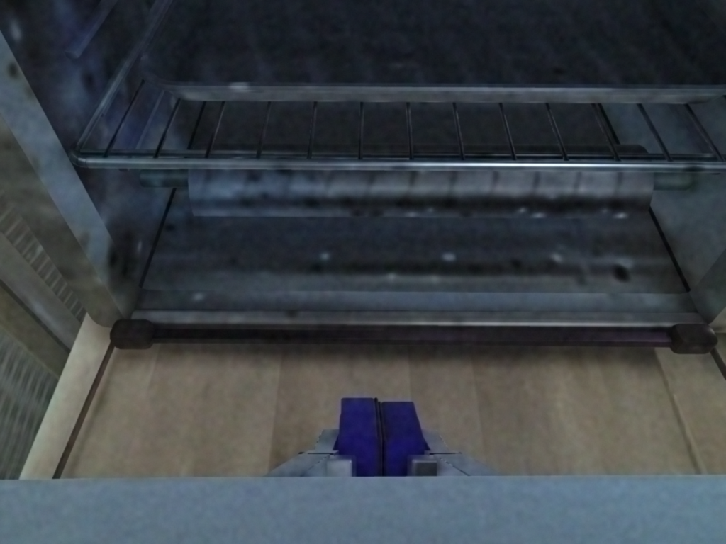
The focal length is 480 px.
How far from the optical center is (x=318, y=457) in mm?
112

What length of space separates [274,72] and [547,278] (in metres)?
0.169

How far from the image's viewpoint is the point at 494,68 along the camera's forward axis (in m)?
0.215

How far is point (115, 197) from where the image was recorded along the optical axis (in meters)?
0.227

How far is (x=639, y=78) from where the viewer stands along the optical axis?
8.28 inches

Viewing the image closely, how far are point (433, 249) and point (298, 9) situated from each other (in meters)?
0.144

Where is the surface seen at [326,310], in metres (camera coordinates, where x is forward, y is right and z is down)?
(0.235, -0.018, 0.019)

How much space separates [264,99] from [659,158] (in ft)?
0.515

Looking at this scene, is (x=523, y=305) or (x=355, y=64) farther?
(x=523, y=305)

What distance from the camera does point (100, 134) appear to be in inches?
8.39

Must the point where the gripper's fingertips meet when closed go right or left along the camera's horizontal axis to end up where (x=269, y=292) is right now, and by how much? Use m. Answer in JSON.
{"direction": "left", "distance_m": 0.052}

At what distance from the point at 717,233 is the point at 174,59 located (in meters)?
0.263

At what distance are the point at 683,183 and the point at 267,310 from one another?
219mm

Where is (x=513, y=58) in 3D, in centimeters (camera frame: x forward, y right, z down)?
(22.0, 6.9, -9.8)

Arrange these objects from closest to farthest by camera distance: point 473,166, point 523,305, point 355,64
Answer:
point 473,166, point 355,64, point 523,305

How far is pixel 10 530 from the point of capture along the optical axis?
6.6 centimetres

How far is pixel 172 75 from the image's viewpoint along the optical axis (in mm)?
210

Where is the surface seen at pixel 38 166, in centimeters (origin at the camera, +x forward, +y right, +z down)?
(17.2, -11.6, -3.8)

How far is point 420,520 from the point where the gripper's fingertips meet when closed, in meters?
0.086

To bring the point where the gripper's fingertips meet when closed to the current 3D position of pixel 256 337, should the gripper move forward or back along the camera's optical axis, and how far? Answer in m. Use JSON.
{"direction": "forward", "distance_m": 0.078}

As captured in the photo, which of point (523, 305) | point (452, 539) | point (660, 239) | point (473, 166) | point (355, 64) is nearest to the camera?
point (452, 539)

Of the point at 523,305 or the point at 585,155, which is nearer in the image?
the point at 585,155

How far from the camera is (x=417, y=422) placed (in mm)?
131

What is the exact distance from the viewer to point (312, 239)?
0.270 m

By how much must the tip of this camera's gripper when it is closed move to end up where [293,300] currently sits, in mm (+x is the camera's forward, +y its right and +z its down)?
(92, -40, -35)

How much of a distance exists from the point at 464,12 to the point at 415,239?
119 millimetres

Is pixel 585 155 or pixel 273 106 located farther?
pixel 273 106
